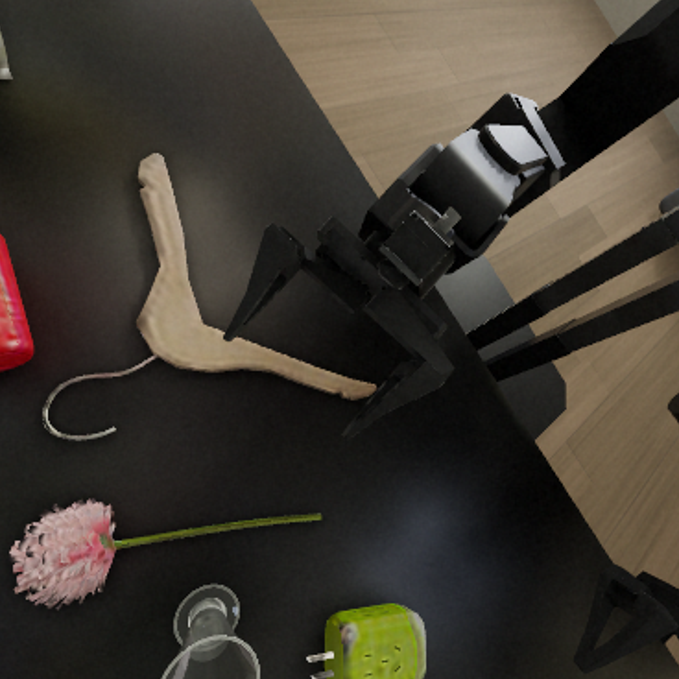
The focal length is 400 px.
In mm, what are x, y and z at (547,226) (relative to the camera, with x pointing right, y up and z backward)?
(985, 498, -1757)

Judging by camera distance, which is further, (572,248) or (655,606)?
(572,248)

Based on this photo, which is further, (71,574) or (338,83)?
(338,83)

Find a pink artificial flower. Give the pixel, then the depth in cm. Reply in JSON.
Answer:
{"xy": [48, 547], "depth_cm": 29.1}

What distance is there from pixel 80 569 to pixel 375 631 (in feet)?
0.70

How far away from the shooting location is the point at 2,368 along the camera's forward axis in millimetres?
345

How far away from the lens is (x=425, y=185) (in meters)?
0.27

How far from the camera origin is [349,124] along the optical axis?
1593mm

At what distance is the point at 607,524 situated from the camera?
1306mm

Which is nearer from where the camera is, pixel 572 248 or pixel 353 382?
pixel 353 382

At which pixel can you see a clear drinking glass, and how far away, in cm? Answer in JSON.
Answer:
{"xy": [205, 661], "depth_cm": 26.8}

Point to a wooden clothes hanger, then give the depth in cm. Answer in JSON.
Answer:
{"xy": [178, 323], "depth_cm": 39.1}

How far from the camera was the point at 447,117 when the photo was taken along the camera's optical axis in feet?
5.85

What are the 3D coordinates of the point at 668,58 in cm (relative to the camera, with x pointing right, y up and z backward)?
(31.9, 26.2, -36.1)

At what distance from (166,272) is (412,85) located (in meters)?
1.76

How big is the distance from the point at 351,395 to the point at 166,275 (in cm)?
20.1

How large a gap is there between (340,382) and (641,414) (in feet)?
5.87

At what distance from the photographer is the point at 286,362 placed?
0.40 meters

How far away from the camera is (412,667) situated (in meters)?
0.29

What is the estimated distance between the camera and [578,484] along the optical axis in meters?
1.33
